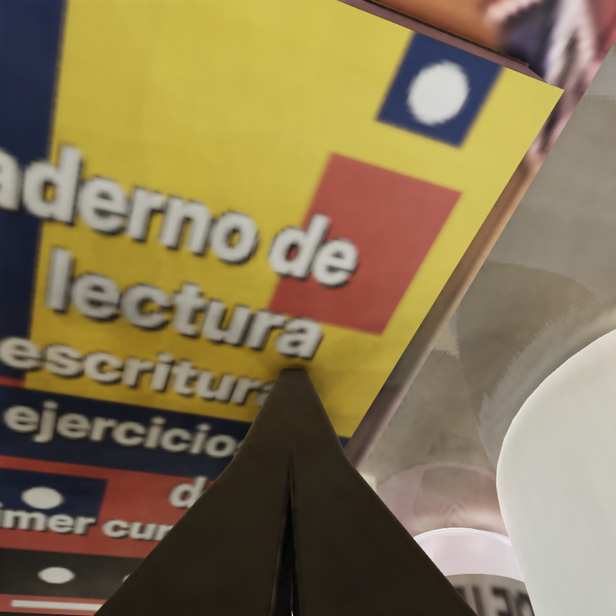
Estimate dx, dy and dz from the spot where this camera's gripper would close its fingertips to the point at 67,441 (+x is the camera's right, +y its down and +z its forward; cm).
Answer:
(-4.4, 1.0, 0.1)

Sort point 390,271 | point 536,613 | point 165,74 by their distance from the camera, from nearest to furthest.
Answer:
point 165,74, point 390,271, point 536,613

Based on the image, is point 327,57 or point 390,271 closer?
point 327,57

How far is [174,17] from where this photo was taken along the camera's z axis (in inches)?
2.75

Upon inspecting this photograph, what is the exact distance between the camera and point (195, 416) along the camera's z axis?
0.114 m

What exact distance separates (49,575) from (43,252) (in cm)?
9.6

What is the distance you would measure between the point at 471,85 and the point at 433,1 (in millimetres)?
15

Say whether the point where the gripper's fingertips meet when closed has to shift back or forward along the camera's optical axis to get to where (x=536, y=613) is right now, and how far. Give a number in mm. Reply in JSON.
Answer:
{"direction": "forward", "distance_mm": 73}

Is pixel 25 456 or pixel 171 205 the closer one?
pixel 171 205

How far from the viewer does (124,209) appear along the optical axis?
0.278 feet

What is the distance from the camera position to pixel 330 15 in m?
0.072

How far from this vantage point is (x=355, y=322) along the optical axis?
0.104 meters

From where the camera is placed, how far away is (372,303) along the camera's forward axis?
10.1cm

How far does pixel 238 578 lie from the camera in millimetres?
56

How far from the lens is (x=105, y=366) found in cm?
10.3

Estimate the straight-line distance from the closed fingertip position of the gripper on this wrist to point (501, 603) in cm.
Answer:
17.1

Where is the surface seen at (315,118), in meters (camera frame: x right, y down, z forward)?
(0.001, -0.026, 0.080)

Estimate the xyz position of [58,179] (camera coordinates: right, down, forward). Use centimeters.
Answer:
(-3.4, -1.8, 8.1)

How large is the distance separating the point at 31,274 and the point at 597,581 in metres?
0.155

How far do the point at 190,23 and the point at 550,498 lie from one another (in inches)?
6.58

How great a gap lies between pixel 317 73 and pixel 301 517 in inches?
2.15

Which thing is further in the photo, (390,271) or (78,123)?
(390,271)

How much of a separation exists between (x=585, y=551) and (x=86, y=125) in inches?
6.37

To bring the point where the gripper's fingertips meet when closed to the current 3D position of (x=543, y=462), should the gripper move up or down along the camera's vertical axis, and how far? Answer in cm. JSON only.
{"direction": "down", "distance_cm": 3.3}

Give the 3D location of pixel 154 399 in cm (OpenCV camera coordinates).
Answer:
(-2.9, 1.7, 11.0)

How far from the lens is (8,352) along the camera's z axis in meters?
0.099

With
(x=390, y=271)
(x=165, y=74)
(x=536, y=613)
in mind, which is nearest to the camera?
(x=165, y=74)
